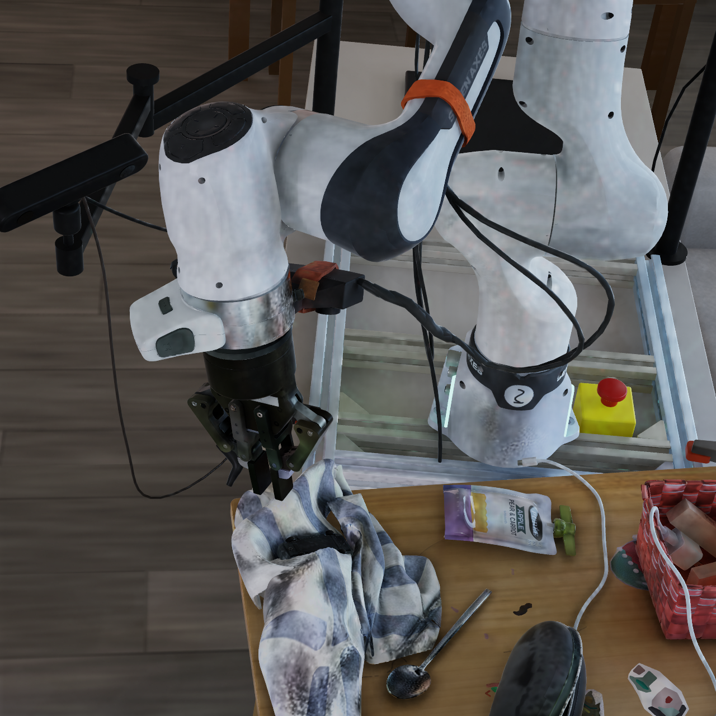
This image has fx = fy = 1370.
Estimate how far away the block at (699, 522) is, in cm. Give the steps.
Actual span: about 2.8 cm
Edges: (689, 537), (706, 514)
Span in pixels = sqrt((706 - 689)^2 + (537 - 514)^2) = 29 px
Distance = focal length * actual span / span in pixels = 1370 * 2.8 / 29 = 132.3 cm
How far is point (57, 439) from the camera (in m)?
2.693
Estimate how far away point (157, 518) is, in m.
2.559
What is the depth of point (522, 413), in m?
1.613
